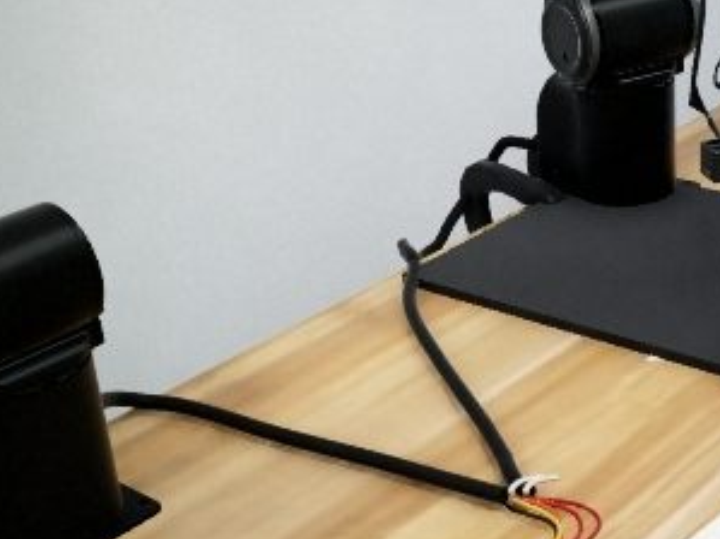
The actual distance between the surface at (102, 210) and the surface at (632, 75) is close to 42 centimeters.
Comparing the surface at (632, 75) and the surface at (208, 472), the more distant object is the surface at (632, 75).
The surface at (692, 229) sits 94 centimeters from the camera.
